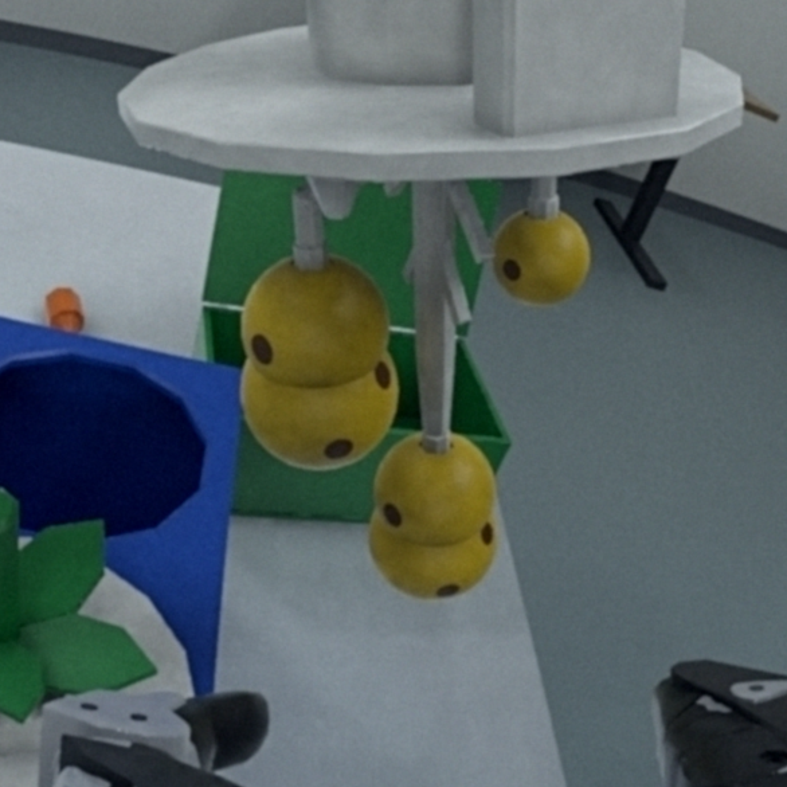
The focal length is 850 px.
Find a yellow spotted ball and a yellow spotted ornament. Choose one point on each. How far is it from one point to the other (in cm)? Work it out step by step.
Yellow spotted ball: pixel (540, 259), depth ≈ 16.0 cm
Yellow spotted ornament: pixel (451, 552), depth ≈ 17.9 cm
Offset across the image ≈ 6.3 cm
Depth offset = 17.9 − 16.0 = 1.9 cm
Distance = √(offset across the image² + depth offset²) = √(6.3² + 1.9²) = 6.6 cm
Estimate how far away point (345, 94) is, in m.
0.12
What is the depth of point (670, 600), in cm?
158.0
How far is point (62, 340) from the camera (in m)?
0.32
